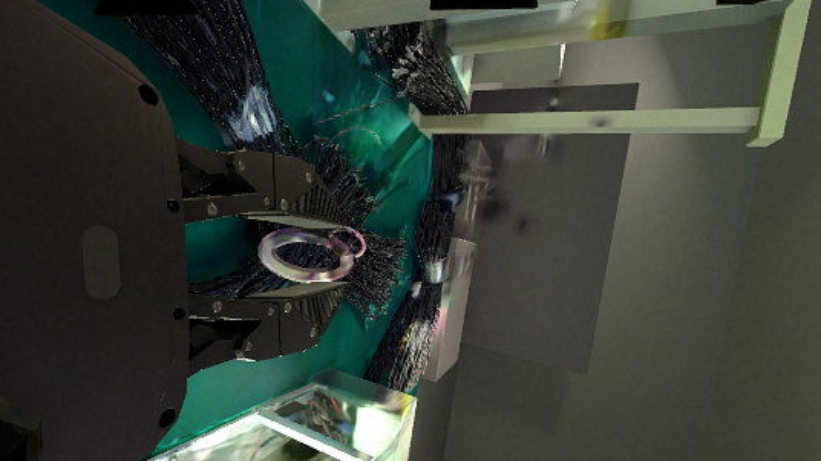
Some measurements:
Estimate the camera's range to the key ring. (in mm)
approx. 189 mm

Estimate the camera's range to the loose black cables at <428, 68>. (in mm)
approx. 589 mm

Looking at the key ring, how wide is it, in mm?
approx. 37 mm

